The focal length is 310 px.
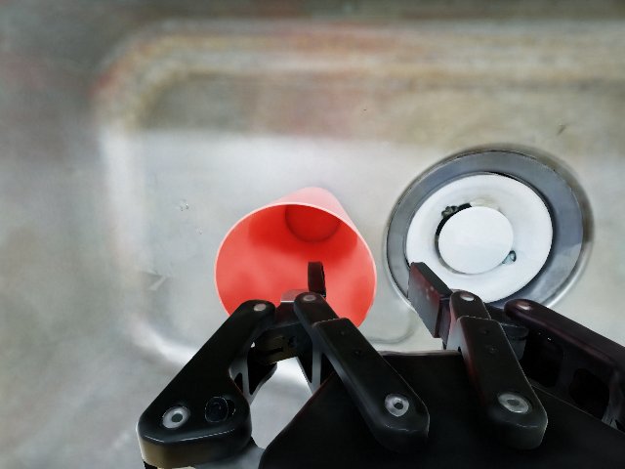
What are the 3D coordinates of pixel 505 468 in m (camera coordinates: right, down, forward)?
(0.038, 0.046, 0.061)

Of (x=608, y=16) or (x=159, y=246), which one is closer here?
(x=608, y=16)

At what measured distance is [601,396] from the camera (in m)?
0.099

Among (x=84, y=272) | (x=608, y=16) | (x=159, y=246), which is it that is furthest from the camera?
(x=159, y=246)

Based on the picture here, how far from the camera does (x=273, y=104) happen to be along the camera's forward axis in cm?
28.8

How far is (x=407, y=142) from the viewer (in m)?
0.286

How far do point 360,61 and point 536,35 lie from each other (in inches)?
5.12

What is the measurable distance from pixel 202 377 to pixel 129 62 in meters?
0.303

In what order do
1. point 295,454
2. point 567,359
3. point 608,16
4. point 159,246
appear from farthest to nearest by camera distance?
point 159,246 → point 608,16 → point 567,359 → point 295,454

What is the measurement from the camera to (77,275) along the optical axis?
11.34 inches

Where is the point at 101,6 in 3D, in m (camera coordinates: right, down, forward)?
(-0.146, -0.158, 0.215)

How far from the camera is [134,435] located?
28.4 centimetres

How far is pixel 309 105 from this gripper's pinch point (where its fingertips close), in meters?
0.186

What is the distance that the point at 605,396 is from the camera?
98 millimetres

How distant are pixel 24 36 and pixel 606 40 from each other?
0.407 meters

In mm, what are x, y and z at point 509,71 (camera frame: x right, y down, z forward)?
(160, -132, 253)

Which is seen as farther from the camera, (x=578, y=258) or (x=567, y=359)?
(x=578, y=258)

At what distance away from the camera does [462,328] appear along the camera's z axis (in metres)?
0.096

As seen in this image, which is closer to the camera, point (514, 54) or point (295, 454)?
point (295, 454)

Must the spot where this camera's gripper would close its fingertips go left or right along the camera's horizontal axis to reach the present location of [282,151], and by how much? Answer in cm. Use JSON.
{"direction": "left", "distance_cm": 5.7}

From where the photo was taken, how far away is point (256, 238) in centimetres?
23.2

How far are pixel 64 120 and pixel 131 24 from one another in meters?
0.097

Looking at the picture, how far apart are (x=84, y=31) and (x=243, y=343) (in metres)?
0.270

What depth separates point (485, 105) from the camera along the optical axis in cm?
26.6

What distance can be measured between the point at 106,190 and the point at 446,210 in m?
0.346

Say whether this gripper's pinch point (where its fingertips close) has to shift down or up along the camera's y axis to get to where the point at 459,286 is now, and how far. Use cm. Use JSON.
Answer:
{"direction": "down", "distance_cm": 3.5}

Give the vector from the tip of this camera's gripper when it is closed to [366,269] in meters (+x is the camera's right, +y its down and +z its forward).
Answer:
(0.005, -0.002, 0.017)
